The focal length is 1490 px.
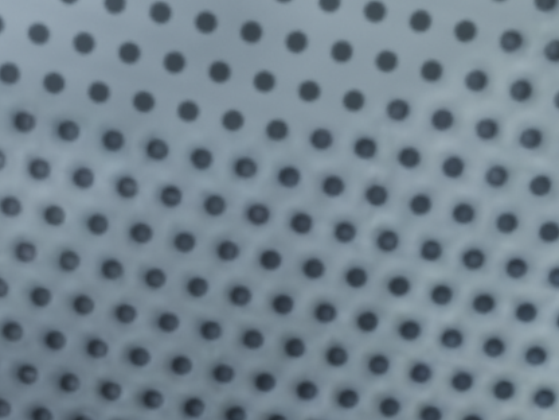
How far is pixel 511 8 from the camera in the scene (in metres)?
0.16

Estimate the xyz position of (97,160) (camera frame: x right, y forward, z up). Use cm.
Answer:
(-2.0, 16.7, 0.5)

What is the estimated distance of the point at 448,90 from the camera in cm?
16.5

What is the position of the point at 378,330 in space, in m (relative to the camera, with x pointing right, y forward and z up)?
(0.011, 0.172, -0.014)

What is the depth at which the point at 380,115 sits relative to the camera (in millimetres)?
165

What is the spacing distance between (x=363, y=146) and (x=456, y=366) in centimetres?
2.9

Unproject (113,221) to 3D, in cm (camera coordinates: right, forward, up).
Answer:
(-1.9, 16.9, -0.1)

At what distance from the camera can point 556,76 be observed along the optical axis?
0.16 m

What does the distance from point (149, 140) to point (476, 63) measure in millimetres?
37

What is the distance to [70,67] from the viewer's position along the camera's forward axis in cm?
16.5

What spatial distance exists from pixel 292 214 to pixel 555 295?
0.104 feet

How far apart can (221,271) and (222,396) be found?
0.051 feet

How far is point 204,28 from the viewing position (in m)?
0.16

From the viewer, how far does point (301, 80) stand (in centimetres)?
16.5

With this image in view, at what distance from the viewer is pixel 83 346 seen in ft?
0.57

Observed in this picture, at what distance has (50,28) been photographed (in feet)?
0.54
